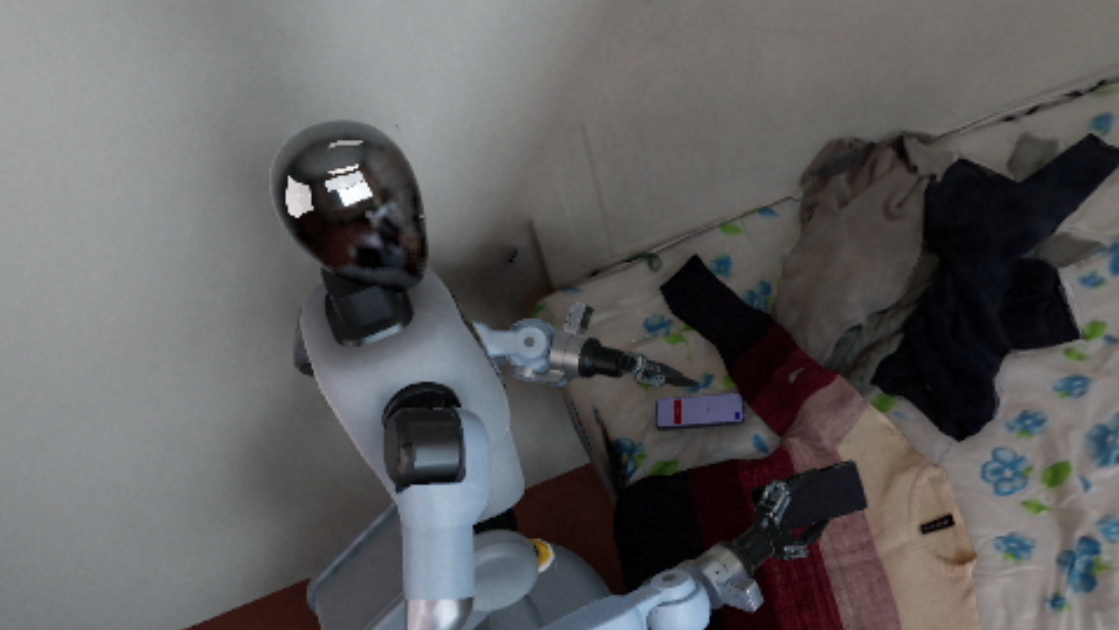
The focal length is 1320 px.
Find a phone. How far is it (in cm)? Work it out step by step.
Position in the image: (670, 413)
Opposite edges: (655, 415), (744, 408)
Apparent size = √((744 - 655)² + (415 - 408)²) = 89 px
Actual size ≈ 15.8 cm
Distance from the camera = focal length × actual size / apparent size = 1320 × 15.8 / 89 = 234.3 cm
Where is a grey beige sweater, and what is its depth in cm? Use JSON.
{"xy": [874, 338], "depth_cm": 236.0}
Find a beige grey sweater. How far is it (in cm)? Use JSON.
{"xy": [888, 188], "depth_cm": 257.7}
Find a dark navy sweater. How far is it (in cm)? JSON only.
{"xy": [991, 270], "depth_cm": 236.7}
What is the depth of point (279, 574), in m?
2.831
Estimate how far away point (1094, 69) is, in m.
2.746
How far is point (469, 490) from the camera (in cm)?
164.1
